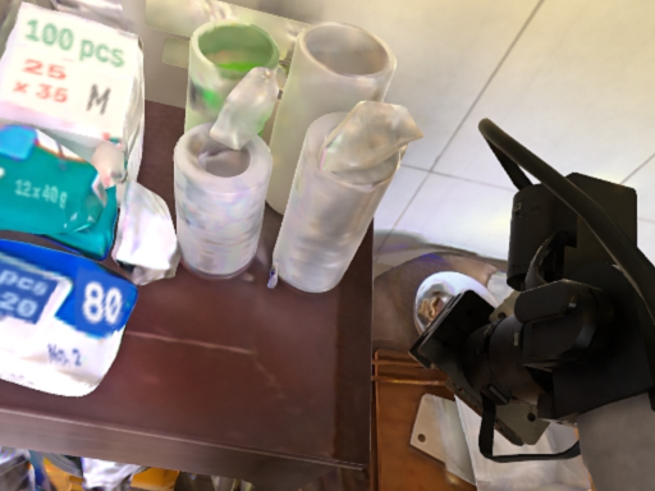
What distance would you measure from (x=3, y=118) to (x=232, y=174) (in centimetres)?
17.9

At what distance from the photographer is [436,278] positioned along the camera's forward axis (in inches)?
29.55

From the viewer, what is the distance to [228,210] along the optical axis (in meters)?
0.375

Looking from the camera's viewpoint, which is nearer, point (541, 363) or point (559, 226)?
point (541, 363)

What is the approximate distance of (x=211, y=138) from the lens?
386mm

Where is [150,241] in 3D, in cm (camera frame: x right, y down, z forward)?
(-14.9, -0.4, 42.3)

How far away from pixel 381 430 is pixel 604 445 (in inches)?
18.45

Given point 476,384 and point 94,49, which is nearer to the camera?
point 476,384

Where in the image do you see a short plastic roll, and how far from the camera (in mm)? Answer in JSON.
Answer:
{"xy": [225, 186], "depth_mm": 364}

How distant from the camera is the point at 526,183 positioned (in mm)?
383

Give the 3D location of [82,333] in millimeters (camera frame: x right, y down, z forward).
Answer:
(-179, 64, 367)

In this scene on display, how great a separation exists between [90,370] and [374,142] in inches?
10.04

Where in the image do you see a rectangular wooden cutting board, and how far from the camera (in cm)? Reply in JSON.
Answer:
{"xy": [407, 477], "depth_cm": 63.4}

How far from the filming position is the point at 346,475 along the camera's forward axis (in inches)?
24.75

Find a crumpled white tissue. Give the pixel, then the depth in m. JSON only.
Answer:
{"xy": [150, 248], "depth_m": 0.421}

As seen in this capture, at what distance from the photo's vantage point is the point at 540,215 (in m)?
0.316

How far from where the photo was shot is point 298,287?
463 millimetres

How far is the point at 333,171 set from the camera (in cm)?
34.4

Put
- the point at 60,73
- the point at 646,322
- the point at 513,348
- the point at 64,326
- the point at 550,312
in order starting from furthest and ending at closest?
the point at 60,73 > the point at 64,326 > the point at 513,348 > the point at 550,312 > the point at 646,322

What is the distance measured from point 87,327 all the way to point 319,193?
0.197m
